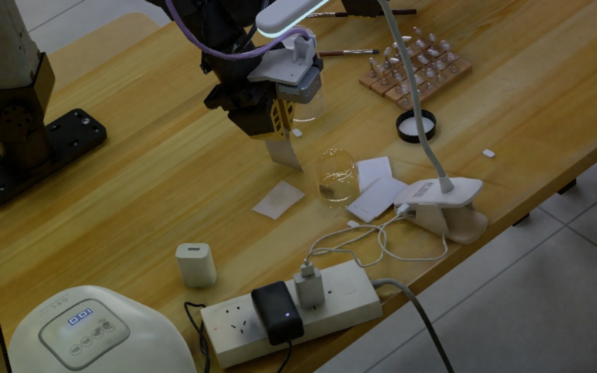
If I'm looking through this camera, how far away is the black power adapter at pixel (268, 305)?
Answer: approx. 1.92 meters
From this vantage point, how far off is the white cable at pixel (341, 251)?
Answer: approx. 1.90 meters
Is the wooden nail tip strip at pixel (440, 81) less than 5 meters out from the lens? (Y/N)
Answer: Y
